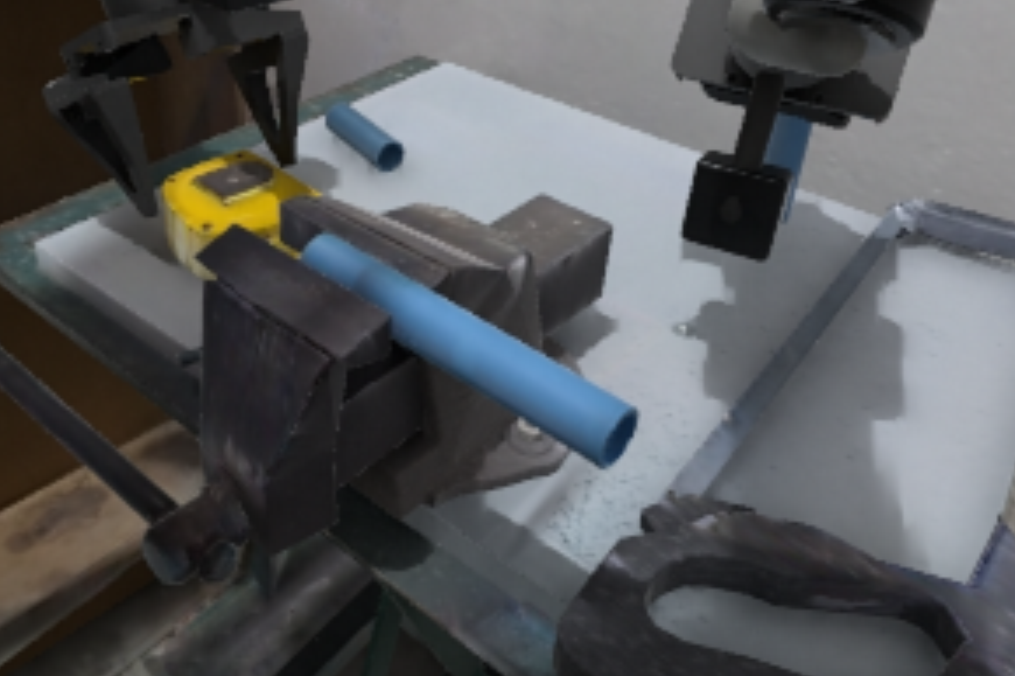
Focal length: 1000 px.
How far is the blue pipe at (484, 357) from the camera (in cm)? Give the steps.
Real size ≈ 13.2 cm
Edges: (304, 249), (628, 444)
Size in the image = sqrt((628 - 304)^2 + (444 - 249)^2) = 378 px
Distance = focal length * real size / size in the image = 1000 * 13.2 / 378 = 34.9 cm
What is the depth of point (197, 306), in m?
0.535
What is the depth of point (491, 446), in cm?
44.1
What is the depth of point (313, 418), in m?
0.347
